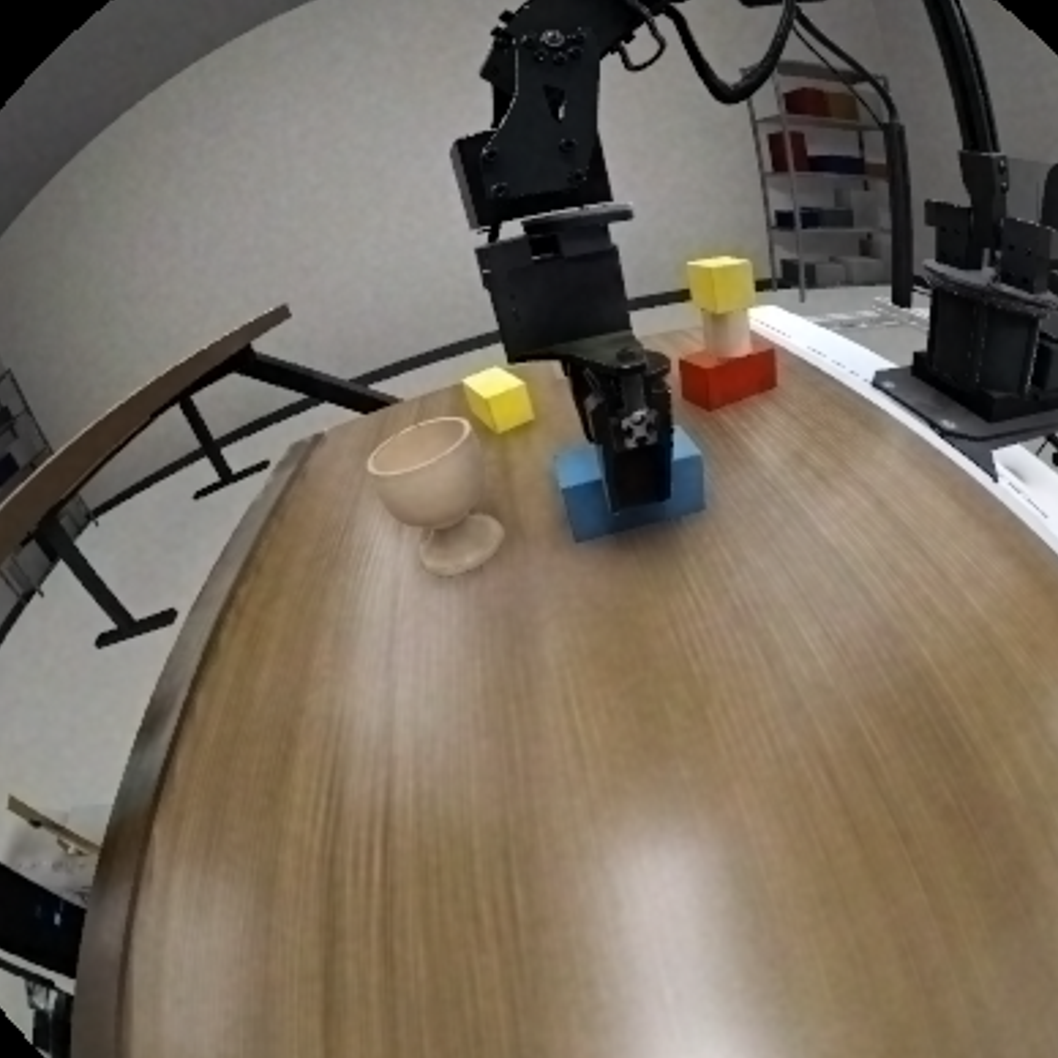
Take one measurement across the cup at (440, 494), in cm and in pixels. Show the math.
True span ≈ 7.2 cm
Edges: (407, 428), (477, 566)
Span in the image = √((477 − 407)² + (566 − 428)²) = 155 px
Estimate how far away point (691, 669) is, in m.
0.154
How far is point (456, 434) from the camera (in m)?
0.213
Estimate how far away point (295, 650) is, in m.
0.205
